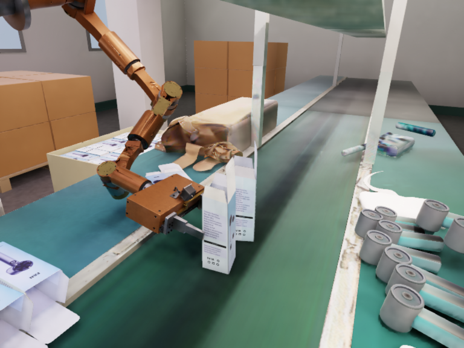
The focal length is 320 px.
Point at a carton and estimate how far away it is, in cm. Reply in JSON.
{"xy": [220, 190], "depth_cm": 55.5}
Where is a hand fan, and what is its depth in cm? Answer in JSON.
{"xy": [397, 304], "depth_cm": 48.6}
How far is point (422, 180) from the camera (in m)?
1.070
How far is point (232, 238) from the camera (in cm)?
62.5
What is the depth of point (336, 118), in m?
1.952
